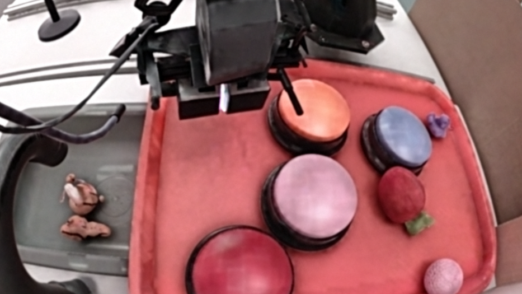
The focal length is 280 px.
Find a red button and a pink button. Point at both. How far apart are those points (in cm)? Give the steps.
Red button: pixel (238, 286), depth ≈ 17.9 cm
Pink button: pixel (320, 189), depth ≈ 21.5 cm
Offset in the image plane ≈ 9.1 cm
Depth offset = 21.5 - 17.9 = 3.6 cm
Total distance = √(offset in the image plane² + depth offset²) = √(9.1² + 3.6²) = 9.8 cm
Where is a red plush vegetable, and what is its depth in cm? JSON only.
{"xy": [409, 204], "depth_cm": 22.0}
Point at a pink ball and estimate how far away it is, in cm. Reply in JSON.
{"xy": [437, 285], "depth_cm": 20.2}
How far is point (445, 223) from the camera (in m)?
0.262
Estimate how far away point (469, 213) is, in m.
0.271
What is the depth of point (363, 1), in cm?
26.7
